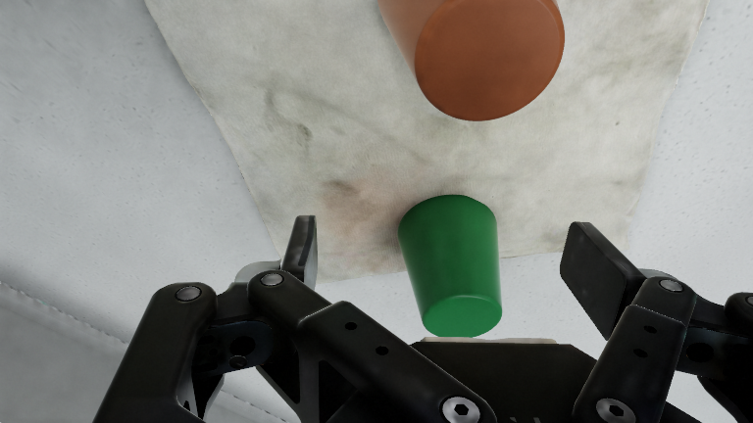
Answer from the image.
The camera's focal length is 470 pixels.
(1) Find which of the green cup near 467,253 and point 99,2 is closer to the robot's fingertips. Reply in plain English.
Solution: Pretty sure it's the green cup near 467,253.
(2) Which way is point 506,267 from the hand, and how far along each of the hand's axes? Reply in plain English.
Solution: You'd move 0.099 metres right, 0.140 metres down and 0.195 metres forward.
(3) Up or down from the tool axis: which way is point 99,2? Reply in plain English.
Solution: In the gripper frame, pointing straight at point 99,2 requires the gripper to move up.
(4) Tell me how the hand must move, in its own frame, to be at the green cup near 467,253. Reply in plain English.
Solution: Measured from the fingertips in the end effector's frame, the green cup near 467,253 lies 0.042 metres right, 0.078 metres down and 0.115 metres forward.
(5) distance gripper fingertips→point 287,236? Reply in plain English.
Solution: The fingertips are 0.221 metres from point 287,236.
